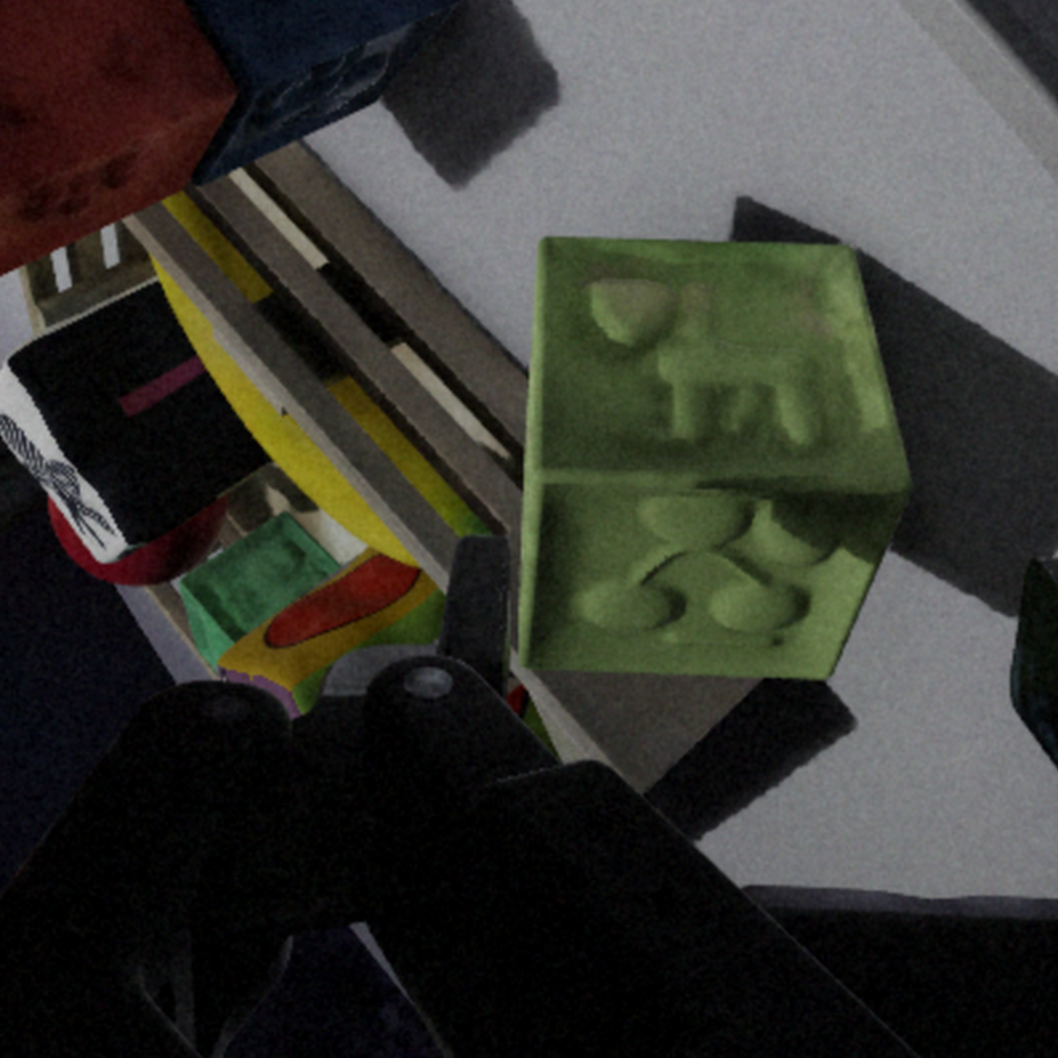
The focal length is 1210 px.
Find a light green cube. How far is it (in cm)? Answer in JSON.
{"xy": [684, 532], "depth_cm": 18.0}
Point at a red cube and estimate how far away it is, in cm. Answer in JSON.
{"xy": [107, 89], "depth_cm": 22.0}
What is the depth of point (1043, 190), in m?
0.174
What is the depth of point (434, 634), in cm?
33.2
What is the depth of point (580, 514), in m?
0.180
